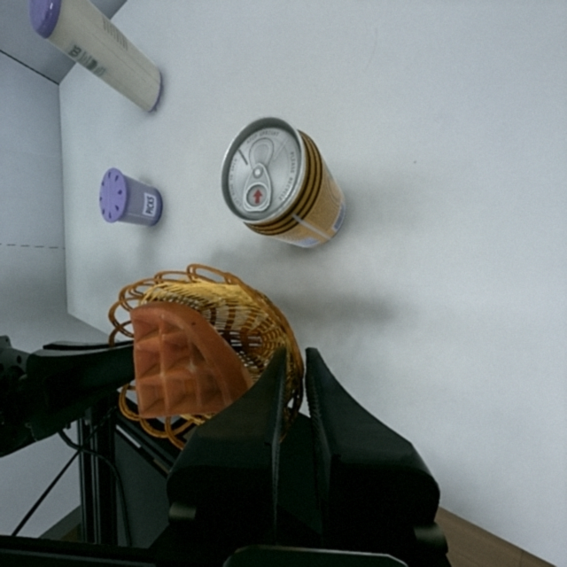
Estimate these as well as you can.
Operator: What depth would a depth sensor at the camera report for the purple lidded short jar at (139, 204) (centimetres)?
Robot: 27.4 centimeters
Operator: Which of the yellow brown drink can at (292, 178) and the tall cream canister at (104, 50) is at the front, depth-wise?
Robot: the yellow brown drink can
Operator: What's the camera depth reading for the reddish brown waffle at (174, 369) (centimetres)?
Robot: 12.2 centimeters
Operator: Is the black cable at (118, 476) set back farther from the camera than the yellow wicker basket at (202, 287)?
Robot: yes
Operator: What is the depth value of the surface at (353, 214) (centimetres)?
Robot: 17.4 centimeters
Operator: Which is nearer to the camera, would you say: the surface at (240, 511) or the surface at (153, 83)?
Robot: the surface at (240, 511)
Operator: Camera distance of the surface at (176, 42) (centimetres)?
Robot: 27.1 centimeters
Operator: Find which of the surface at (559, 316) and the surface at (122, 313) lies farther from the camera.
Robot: the surface at (122, 313)
